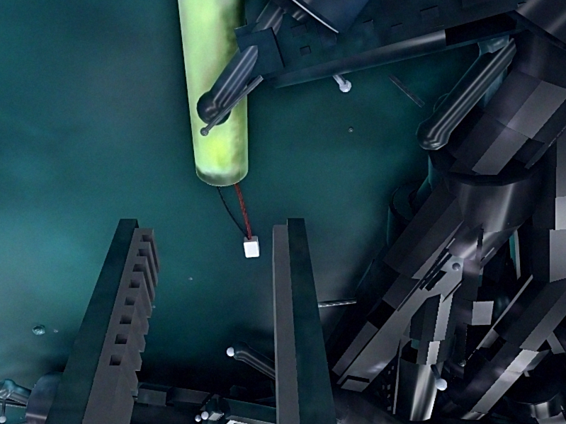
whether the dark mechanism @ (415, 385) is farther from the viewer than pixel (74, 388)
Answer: Yes.
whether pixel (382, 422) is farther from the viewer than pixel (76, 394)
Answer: Yes.
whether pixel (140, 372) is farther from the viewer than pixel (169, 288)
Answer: Yes.
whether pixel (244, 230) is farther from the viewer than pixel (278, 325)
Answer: Yes.
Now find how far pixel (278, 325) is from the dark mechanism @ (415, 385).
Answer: About 109 mm.
